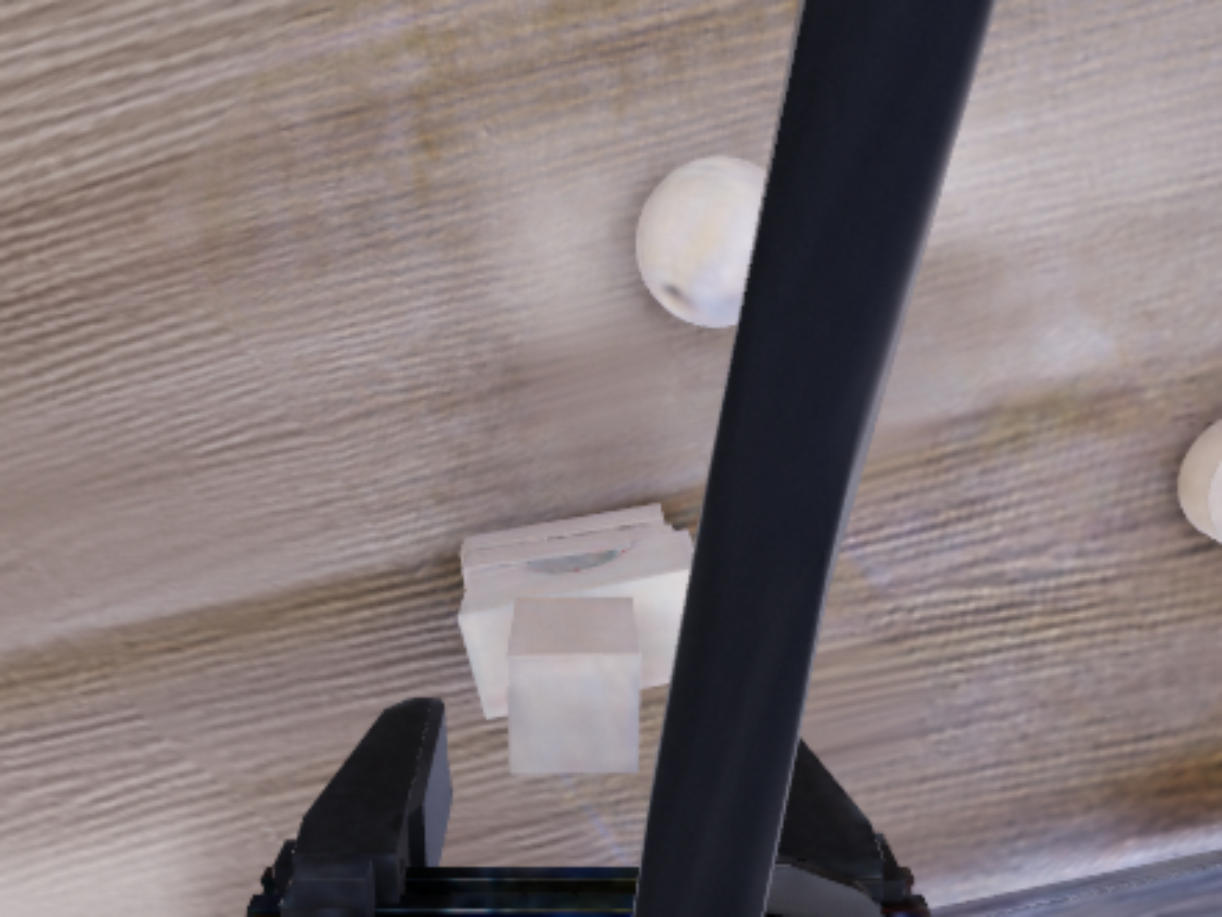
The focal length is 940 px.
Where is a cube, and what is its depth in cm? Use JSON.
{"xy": [570, 662], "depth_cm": 20.0}
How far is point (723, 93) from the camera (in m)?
0.253
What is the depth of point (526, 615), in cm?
21.9
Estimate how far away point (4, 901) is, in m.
0.326
